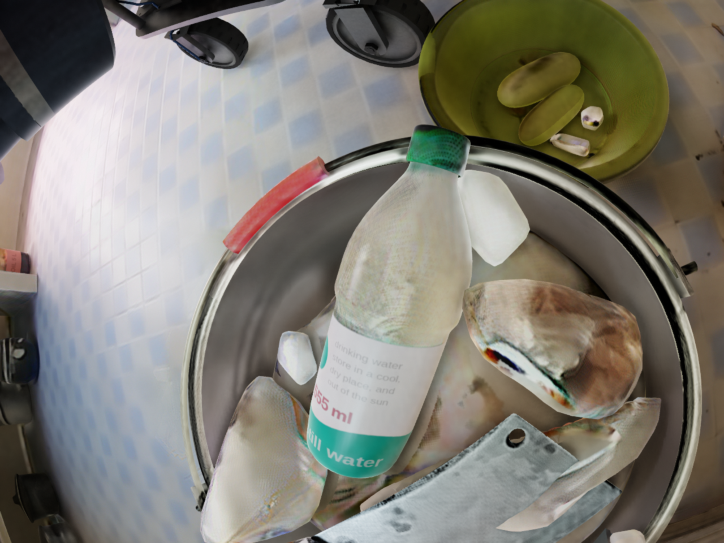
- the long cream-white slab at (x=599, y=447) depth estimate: 147 millimetres
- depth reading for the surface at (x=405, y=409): 176 millimetres
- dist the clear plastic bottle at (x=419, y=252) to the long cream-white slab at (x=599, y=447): 144 millimetres
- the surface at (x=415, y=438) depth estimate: 199 millimetres
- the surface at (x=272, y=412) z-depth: 229 millimetres
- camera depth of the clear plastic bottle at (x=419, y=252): 151 millimetres
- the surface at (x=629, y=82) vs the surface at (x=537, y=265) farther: The surface at (x=629, y=82)
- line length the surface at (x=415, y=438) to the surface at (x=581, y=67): 529 millimetres
